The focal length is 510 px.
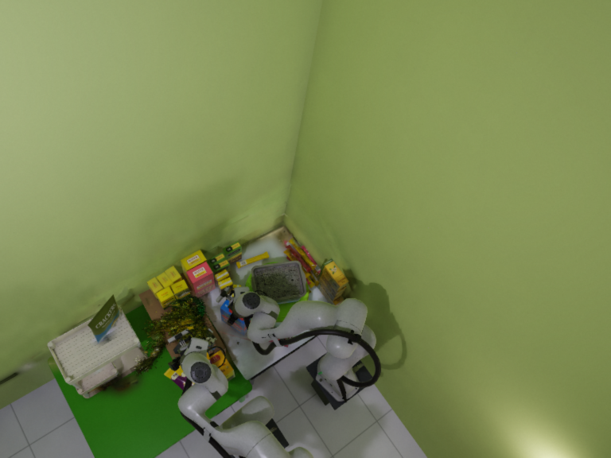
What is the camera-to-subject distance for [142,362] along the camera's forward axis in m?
2.315

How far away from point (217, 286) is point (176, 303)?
0.260m

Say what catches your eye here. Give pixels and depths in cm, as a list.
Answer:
- tea box [335,281]: 240.2 cm
- pink snack box [200,285]: 241.1 cm
- gray container [254,283]: 241.6 cm

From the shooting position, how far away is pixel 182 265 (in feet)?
7.839

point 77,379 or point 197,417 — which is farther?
point 77,379

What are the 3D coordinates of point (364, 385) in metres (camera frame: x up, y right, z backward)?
(-0.621, 0.235, -2.022)

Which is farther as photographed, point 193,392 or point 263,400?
point 263,400

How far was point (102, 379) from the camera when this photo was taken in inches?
88.23

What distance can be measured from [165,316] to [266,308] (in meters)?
0.553

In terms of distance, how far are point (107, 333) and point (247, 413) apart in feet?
2.358

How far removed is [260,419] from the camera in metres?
1.937

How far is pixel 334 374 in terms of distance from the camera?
6.740 feet

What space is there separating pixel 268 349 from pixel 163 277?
0.624 metres

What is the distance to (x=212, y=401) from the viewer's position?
68.58 inches

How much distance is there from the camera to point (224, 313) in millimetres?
2348

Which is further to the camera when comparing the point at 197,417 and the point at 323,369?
the point at 323,369

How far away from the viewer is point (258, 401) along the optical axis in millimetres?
1967

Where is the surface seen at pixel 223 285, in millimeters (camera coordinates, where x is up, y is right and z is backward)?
(-269, -395, -2445)
